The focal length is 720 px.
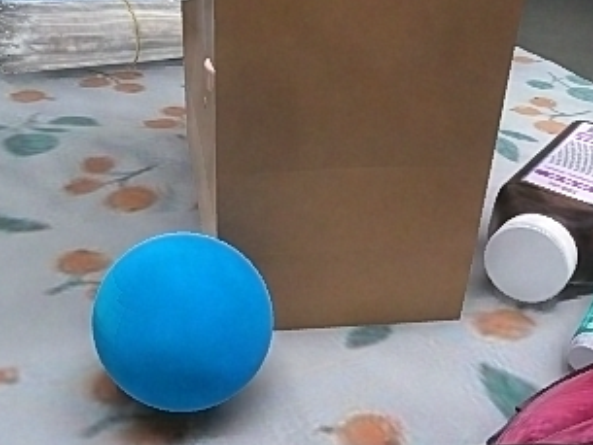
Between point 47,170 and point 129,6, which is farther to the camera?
point 129,6

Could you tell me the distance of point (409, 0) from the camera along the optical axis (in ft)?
0.82

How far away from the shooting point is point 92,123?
481mm

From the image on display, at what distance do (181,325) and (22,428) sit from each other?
0.248 ft

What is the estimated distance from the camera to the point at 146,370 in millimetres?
223

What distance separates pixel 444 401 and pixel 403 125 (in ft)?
0.35

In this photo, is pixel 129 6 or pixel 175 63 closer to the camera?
pixel 129 6

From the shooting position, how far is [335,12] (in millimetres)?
245

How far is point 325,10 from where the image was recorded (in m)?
0.24

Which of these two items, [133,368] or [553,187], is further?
[553,187]

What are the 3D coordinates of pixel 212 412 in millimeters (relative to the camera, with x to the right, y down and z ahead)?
(-31, 70, 257)

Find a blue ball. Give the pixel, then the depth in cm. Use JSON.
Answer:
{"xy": [193, 346], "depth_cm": 22.1}

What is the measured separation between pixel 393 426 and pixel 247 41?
0.14 m

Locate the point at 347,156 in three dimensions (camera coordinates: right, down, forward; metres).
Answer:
(0.019, -0.024, 0.273)

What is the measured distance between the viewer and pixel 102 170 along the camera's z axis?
16.59 inches

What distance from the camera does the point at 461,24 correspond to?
25.7 cm

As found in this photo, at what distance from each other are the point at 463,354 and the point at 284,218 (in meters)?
0.10

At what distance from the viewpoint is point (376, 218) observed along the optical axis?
0.940 feet
